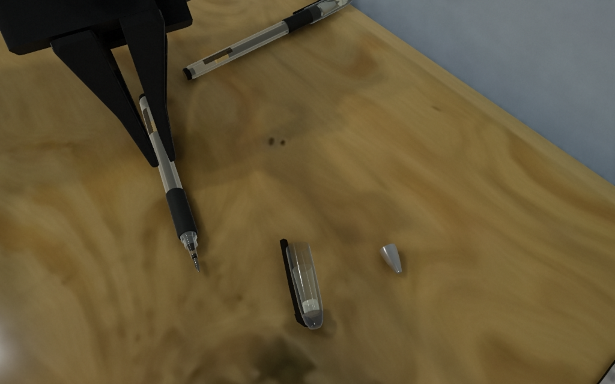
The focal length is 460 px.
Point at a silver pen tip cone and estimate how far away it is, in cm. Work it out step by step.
Pixel: (390, 257)
Edges: (386, 245), (399, 272)
Span in the image = √((399 - 386)² + (272 - 245)²) = 30 px
Real span ≈ 1.5 cm
Depth = focal length × real span / span in the image = 460 × 1.5 / 30 = 23.0 cm
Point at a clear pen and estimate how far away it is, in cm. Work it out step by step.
Pixel: (244, 48)
Edges: (184, 76), (311, 14)
Span in the image = √((311 - 184)² + (76 - 14)²) = 141 px
Real span ≈ 10.7 cm
Depth = focal length × real span / span in the image = 460 × 10.7 / 141 = 34.9 cm
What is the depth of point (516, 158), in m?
0.278
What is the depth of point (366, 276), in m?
0.237
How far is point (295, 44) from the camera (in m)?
0.344
